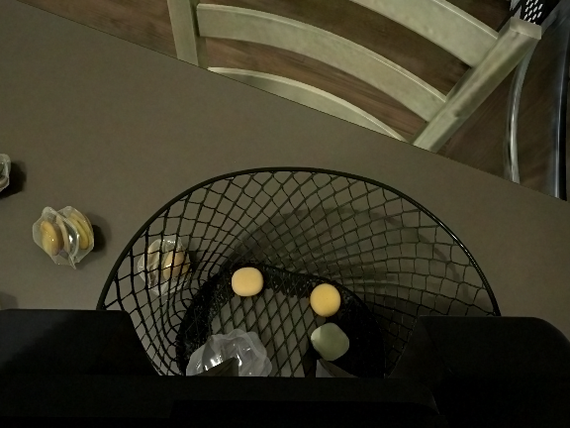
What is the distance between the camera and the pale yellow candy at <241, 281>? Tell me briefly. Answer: 28.1 cm, roughly.
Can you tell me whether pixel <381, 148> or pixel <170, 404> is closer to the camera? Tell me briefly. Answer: pixel <170, 404>
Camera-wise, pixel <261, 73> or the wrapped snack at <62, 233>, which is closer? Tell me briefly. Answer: the wrapped snack at <62, 233>
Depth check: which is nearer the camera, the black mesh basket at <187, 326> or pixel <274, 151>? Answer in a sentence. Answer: Pretty sure it's the black mesh basket at <187, 326>.
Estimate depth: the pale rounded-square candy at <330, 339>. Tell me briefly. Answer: 27.3 cm from the camera.
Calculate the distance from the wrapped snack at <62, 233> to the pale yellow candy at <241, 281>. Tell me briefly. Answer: Best guess: 12.8 cm.
